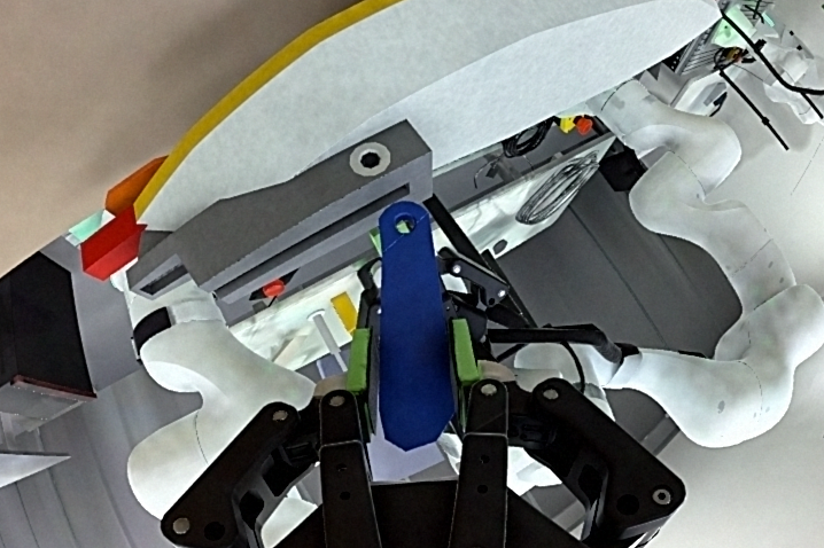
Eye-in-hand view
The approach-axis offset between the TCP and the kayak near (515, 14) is 0.073 meters.
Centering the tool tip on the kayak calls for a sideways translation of 0.054 meters to the right.
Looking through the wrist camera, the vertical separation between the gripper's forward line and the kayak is 0.146 meters up.
